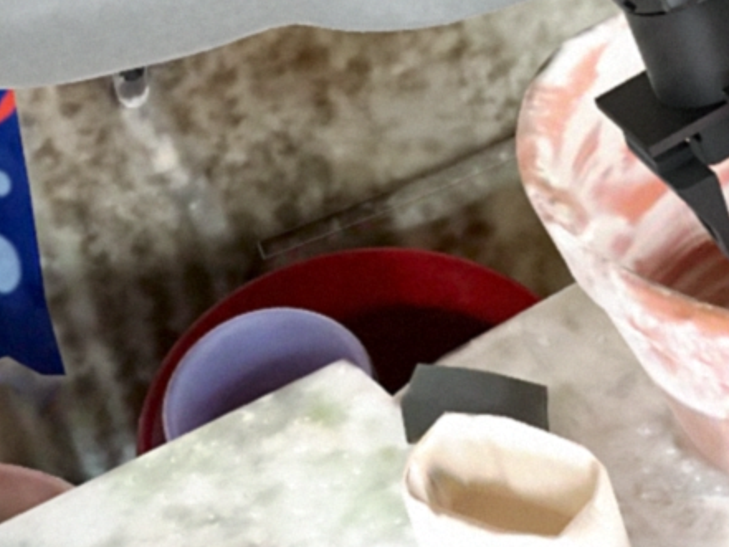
Tell me the distance from the viewpoint to pixel x=32, y=314. In meters, please. Number only.
=> 1.97
Which is farther out, pixel x=554, y=71 or pixel x=154, y=390?
=> pixel x=154, y=390
please estimate depth for pixel x=549, y=228
In meters, please. Number only.
=> 1.32
